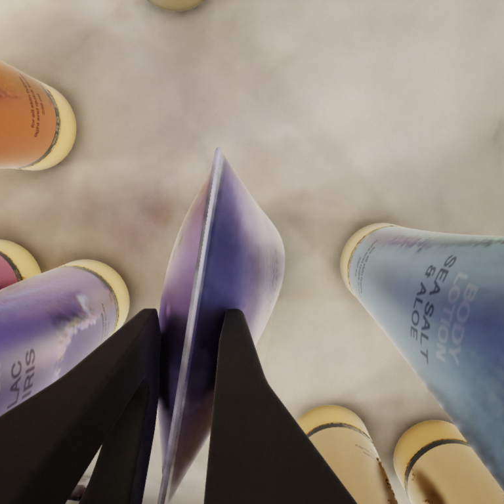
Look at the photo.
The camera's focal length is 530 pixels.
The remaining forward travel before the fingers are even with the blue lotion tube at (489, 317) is 2.2cm.
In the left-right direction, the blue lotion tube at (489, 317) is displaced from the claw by 7.6cm right.
